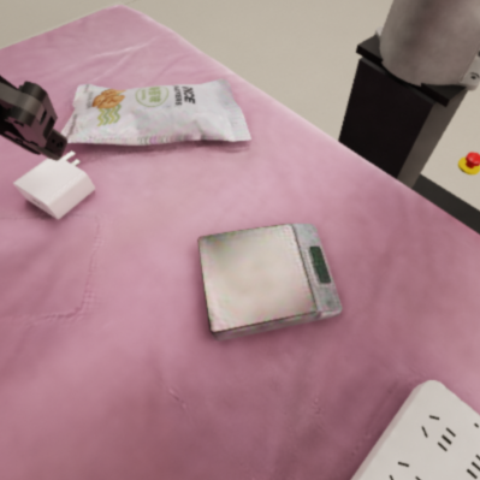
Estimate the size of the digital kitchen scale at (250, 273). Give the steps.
Real size ≈ 12.1 cm
Edges: (204, 289), (328, 265)
Apparent size = √((328 − 204)² + (289 − 265)²) = 126 px
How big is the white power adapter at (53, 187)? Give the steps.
Real size ≈ 5.8 cm
Edges: (32, 203), (79, 169)
Apparent size = √((79 − 32)² + (203 − 169)²) = 58 px
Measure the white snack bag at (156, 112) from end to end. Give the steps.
Real size ≈ 20.2 cm
Edges: (71, 116), (240, 109)
Apparent size = √((240 − 71)² + (116 − 109)²) = 169 px
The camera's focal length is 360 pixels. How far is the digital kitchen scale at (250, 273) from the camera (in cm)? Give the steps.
Distance = focal length × real size ÷ apparent size = 360 × 12.1 ÷ 126 = 34.6 cm
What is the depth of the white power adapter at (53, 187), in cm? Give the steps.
Distance = focal length × real size ÷ apparent size = 360 × 5.8 ÷ 58 = 36.0 cm
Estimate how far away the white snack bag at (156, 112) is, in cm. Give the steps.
Distance = focal length × real size ÷ apparent size = 360 × 20.2 ÷ 169 = 43.0 cm
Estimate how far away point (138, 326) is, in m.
0.321
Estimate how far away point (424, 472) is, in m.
0.254
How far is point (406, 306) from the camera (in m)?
0.350
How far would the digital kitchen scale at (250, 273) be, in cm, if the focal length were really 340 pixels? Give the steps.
Distance = focal length × real size ÷ apparent size = 340 × 12.1 ÷ 126 = 32.7 cm
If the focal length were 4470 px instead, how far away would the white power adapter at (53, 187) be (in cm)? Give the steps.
Distance = focal length × real size ÷ apparent size = 4470 × 5.8 ÷ 58 = 447.0 cm
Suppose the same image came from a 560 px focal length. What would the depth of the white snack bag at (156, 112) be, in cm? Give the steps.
Distance = focal length × real size ÷ apparent size = 560 × 20.2 ÷ 169 = 66.9 cm
